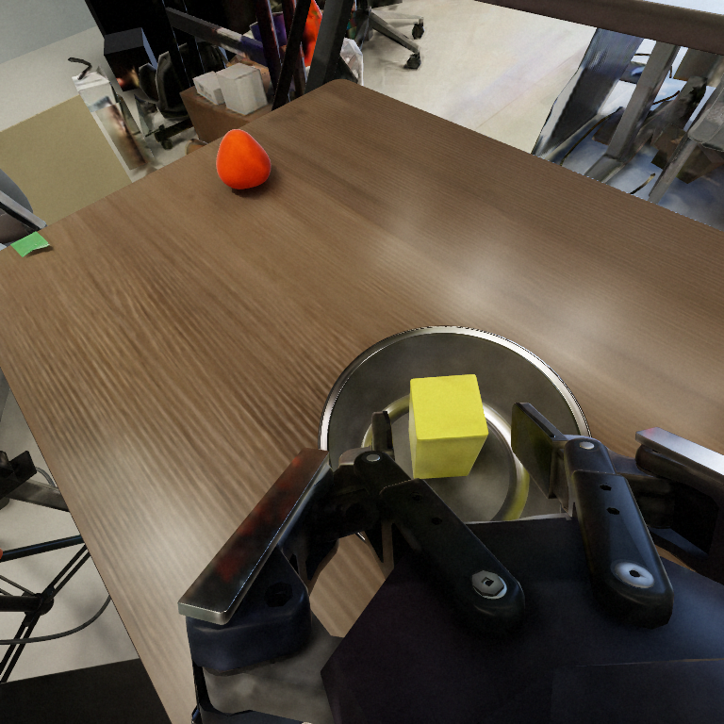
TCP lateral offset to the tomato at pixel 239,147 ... left 14 centimeters
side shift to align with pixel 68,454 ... left 22 centimeters
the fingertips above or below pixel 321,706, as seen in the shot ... above
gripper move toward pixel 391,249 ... left 2 centimeters / up 8 centimeters / forward 17 centimeters
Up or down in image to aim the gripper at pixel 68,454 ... down
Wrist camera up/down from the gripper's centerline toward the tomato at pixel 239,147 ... up
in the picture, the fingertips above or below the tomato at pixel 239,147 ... below
